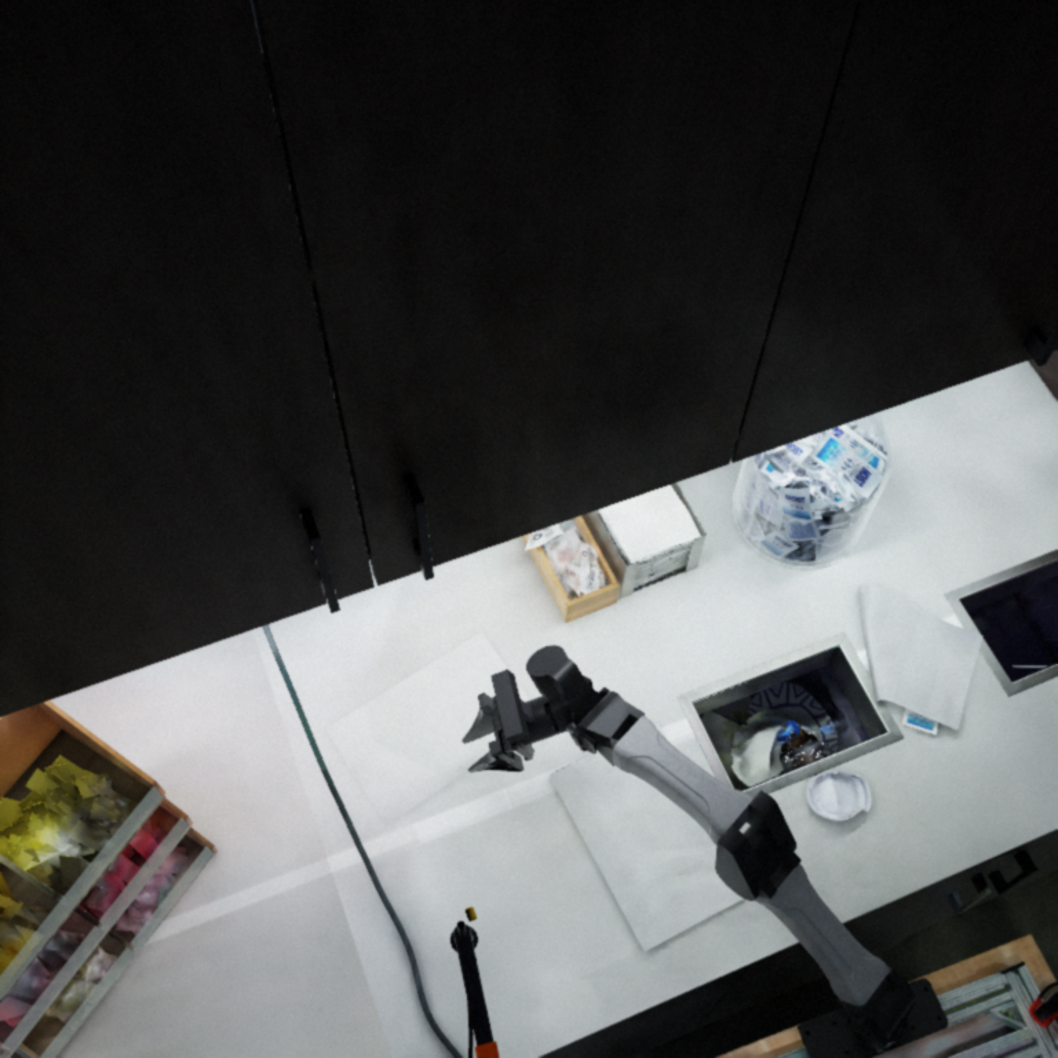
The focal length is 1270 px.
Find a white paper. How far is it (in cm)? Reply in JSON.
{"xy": [926, 674], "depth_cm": 194.7}
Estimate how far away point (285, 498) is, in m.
1.14
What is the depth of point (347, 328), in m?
0.97
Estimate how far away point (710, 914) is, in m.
1.77
